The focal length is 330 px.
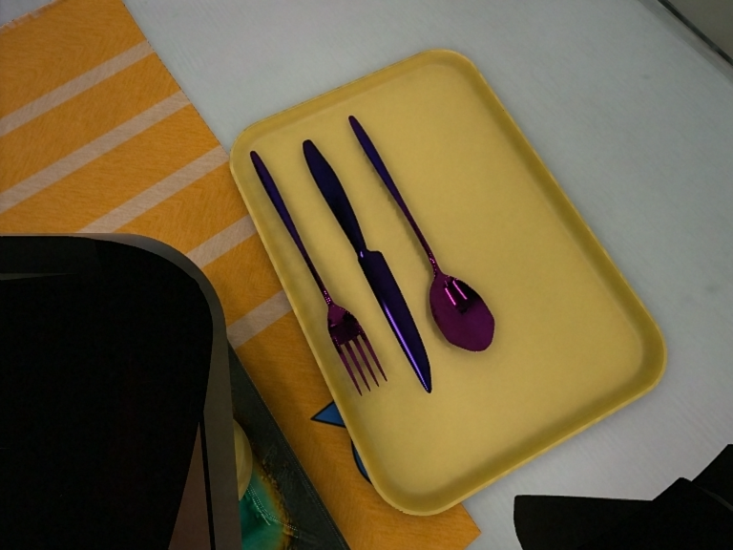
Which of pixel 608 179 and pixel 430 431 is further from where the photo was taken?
pixel 608 179

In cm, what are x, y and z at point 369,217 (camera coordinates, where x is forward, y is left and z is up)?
(26.2, -0.3, 4.5)

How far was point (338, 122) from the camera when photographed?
11.12 inches

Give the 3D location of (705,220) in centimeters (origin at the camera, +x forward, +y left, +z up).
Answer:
(26.3, -26.7, 4.3)

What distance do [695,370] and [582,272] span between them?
0.331 feet

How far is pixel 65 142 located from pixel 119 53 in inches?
3.80

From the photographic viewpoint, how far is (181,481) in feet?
0.047

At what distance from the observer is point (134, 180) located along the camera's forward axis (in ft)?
0.905

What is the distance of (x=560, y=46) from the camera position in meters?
0.302

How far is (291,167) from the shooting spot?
0.273 metres

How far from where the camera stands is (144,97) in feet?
0.964

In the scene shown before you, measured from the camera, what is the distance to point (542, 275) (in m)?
0.251

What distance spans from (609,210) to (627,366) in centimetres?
12.0

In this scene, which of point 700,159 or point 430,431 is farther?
point 700,159

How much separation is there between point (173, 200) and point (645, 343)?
0.372 metres

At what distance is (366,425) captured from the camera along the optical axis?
22.8 cm
